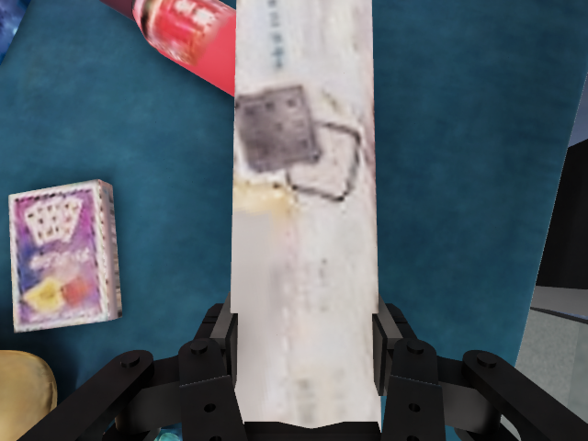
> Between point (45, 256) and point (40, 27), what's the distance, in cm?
18.2 cm.
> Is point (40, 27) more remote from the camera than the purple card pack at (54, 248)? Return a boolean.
True
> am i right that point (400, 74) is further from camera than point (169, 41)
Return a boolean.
True
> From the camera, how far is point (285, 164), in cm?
13.4 cm.
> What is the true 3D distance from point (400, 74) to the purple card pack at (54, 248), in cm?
27.2 cm.
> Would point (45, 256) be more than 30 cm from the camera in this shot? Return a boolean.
False
